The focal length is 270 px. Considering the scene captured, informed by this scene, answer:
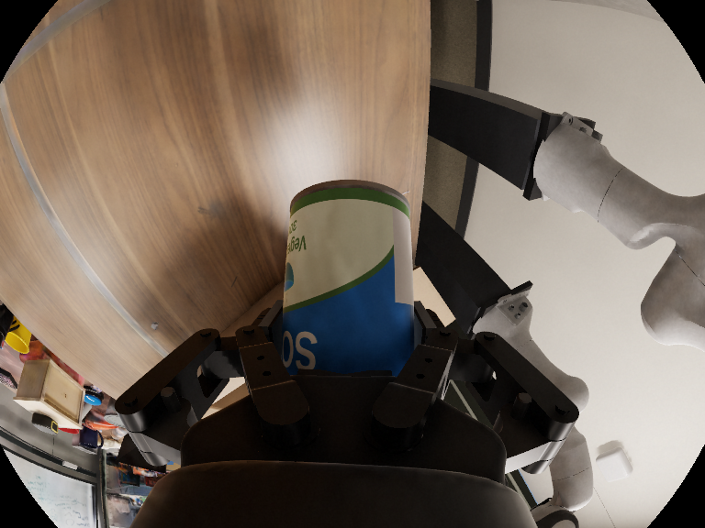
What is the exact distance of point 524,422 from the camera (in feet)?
0.199

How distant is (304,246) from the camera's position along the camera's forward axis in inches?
4.57

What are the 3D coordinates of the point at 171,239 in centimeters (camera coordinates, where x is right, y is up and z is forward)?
(-21.5, 2.9, 27.3)

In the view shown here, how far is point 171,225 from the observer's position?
0.860 feet

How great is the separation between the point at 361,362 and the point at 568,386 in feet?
2.076

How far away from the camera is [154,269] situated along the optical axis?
0.939 ft

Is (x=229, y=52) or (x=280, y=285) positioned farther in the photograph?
(x=280, y=285)

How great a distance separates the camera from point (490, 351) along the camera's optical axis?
89mm

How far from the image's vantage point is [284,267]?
362 mm

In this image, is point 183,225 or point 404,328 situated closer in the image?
point 404,328

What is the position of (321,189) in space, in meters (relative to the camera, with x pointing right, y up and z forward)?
(-0.014, 0.034, 0.119)

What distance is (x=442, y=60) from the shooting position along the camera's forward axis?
984 millimetres

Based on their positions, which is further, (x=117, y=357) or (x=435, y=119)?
(x=435, y=119)

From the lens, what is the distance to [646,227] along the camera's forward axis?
0.215 m

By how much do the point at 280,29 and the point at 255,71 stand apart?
46 millimetres

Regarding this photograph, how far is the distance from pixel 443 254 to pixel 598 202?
0.562 m

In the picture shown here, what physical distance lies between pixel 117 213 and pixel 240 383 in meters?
0.257
